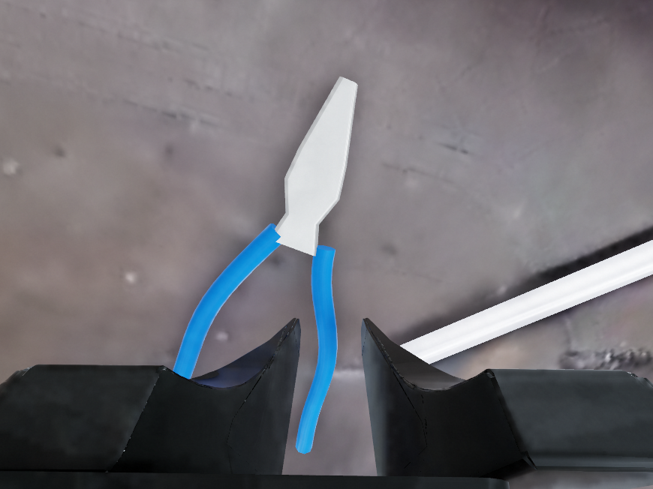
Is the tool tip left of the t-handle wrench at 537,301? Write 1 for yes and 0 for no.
1

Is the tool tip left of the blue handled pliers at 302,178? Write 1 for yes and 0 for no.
0

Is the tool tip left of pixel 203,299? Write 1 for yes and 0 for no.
0

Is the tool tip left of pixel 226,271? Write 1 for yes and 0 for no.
0

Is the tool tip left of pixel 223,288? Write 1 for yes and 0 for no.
0

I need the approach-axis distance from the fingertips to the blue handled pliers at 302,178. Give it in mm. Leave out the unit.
35

